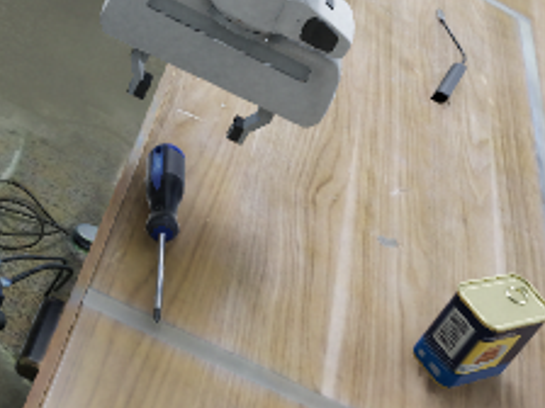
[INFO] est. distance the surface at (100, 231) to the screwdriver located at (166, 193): 0.067 m
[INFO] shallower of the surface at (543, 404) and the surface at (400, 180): the surface at (543, 404)
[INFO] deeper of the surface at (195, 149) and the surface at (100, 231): the surface at (195, 149)
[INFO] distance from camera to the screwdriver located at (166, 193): 1.073 m
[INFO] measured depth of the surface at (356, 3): 1.651 m
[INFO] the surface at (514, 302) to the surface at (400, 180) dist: 0.278 m
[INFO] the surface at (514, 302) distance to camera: 1.103 m
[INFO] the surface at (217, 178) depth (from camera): 1.181 m
